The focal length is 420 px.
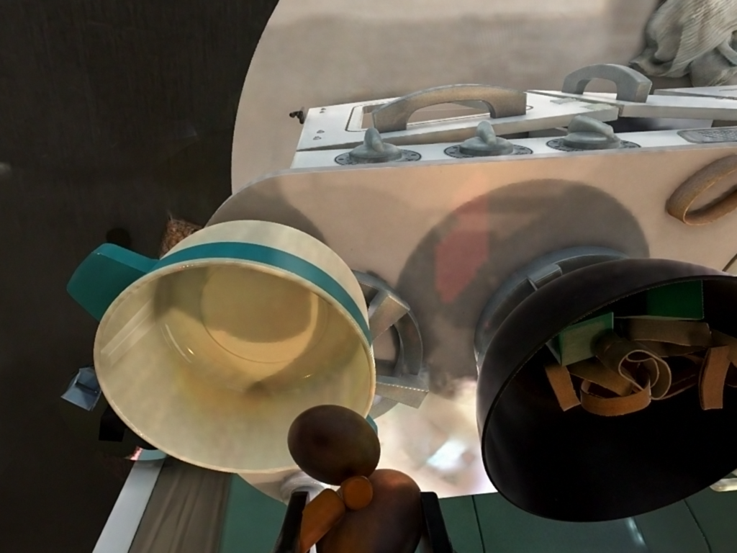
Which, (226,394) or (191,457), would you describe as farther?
(226,394)

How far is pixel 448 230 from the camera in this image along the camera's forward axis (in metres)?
0.26

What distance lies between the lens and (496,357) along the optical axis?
21.4 centimetres

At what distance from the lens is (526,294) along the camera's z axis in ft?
0.89

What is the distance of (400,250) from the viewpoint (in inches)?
10.28

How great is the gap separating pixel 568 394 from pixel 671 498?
88mm

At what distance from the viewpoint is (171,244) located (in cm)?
145.7

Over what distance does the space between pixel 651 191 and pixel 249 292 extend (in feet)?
0.82

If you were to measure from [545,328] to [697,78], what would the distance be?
0.72 meters

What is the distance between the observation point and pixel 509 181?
24.6 cm

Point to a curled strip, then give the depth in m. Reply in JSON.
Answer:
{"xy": [621, 408], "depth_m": 0.239}

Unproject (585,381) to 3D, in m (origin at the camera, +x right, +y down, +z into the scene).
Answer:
(0.140, 0.068, 0.269)

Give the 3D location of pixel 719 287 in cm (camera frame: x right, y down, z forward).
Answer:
(18.7, 0.6, 22.2)

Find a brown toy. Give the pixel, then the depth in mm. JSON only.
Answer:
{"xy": [336, 456], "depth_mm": 144}

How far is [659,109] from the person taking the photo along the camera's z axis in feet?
1.07

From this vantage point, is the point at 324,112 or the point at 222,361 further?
the point at 324,112

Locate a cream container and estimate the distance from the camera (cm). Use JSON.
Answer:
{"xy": [250, 356], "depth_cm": 25.4}

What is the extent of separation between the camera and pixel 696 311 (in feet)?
0.69

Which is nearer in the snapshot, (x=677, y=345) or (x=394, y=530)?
(x=394, y=530)

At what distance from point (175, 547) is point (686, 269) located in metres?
1.60
